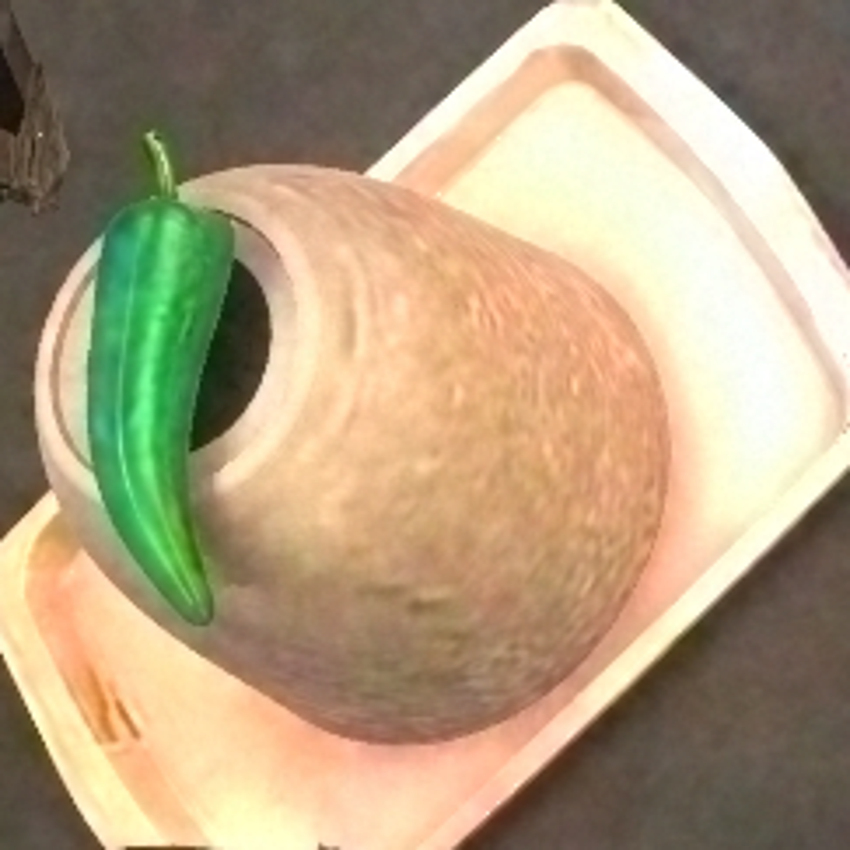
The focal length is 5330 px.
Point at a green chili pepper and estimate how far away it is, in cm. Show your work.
Pixel: (141, 418)
Opposite edges: (145, 573), (169, 157)
Size in pixels = sqrt((169 - 145)^2 + (573 - 157)^2) = 417 px
Physical size: about 9.2 cm
Depth = focal length * physical size / size in pixels = 5330 * 9.2 / 417 = 117.6 cm
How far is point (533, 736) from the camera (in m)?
1.213
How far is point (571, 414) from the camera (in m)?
1.186
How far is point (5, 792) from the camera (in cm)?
128.8
